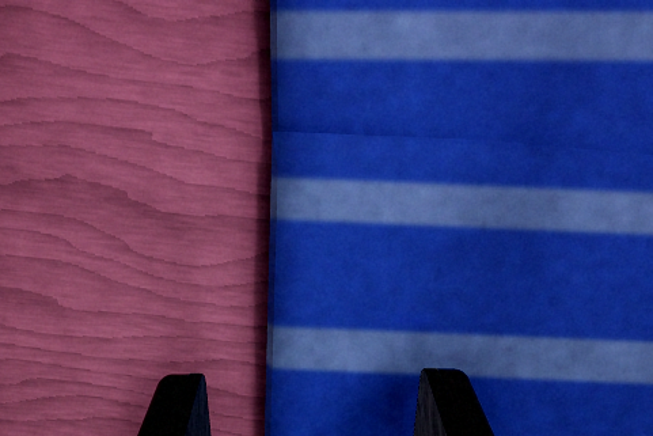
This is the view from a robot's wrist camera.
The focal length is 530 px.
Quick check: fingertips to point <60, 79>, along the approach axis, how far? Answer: 30 mm
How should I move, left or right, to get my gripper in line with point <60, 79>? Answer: left
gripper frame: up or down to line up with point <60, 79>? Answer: up
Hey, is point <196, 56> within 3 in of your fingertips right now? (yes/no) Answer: yes
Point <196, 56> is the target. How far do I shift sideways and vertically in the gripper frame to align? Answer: 20 mm to the left, then 51 mm up
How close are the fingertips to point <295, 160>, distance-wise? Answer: 41 mm
